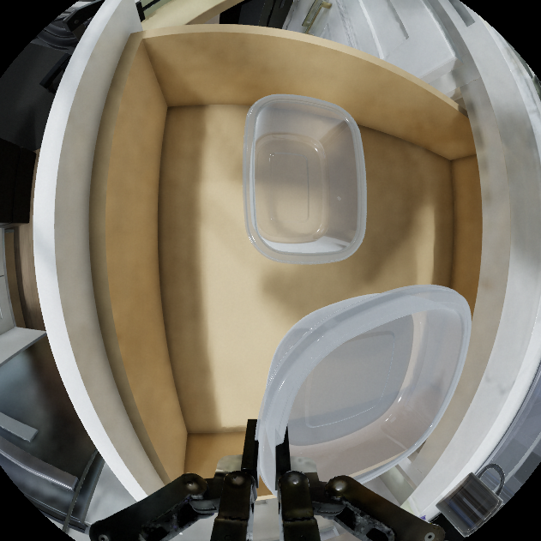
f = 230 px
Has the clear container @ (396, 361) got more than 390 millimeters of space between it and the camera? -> no
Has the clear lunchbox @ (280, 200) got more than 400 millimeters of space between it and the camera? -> no
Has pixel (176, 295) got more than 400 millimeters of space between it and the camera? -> no
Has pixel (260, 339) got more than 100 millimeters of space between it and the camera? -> yes
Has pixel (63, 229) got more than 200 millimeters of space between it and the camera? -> no
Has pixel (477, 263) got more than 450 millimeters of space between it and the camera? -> no
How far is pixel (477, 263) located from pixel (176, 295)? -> 443 millimeters
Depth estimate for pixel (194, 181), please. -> 221 millimeters
